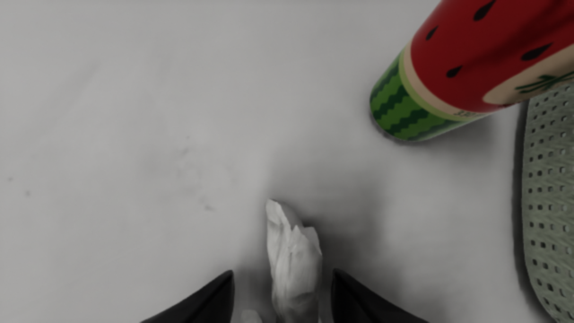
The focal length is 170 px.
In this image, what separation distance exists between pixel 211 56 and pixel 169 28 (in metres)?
0.049

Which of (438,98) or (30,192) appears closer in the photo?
(438,98)

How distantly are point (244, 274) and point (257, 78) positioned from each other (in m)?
0.142

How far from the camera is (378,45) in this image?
0.142m

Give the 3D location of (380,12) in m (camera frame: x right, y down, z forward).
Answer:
(0.084, -0.133, 0.149)

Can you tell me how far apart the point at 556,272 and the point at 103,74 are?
0.323 m

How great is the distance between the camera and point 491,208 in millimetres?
116

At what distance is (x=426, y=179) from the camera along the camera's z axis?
12.0 centimetres

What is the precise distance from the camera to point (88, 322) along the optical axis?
0.102 meters

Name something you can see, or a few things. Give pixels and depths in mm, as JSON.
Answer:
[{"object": "white waste paper", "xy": [304, 265], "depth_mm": 69}]

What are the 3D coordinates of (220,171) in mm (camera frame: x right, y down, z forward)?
(-48, 7, 120)

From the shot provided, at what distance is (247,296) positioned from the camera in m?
0.105

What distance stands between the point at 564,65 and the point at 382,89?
63 mm

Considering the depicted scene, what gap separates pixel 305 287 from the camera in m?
0.067

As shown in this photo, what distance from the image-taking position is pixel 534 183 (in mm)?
104

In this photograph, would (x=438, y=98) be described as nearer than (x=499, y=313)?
Yes

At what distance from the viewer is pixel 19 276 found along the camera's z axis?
10.7cm
